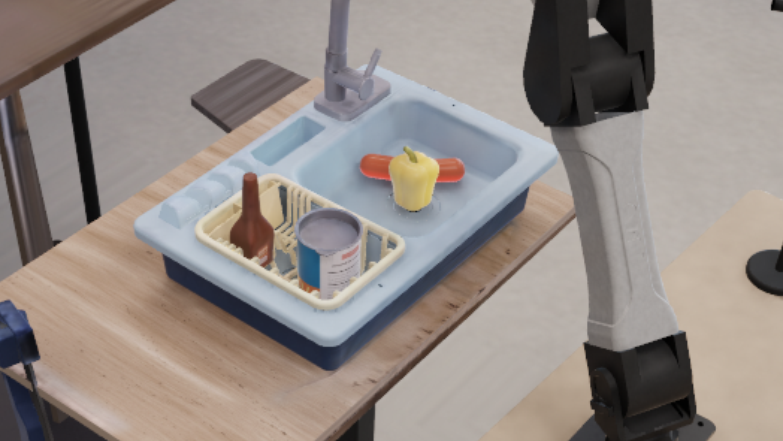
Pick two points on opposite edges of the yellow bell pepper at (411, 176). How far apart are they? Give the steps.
Actual span: about 6.2 cm
Endpoints: (403, 207), (418, 152)
Span in the image = sqrt((418 - 403)^2 + (207 - 152)^2) = 57 px
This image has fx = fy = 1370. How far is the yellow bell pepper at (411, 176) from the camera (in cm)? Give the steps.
Depth = focal length * actual span / span in the image = 1370 * 6.2 / 57 = 149.0 cm
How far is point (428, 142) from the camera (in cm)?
156.0
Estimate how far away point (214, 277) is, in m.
1.321
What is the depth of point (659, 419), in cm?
121.1
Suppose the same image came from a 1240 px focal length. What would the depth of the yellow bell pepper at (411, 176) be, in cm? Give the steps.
Depth = focal length * actual span / span in the image = 1240 * 6.2 / 57 = 134.9 cm
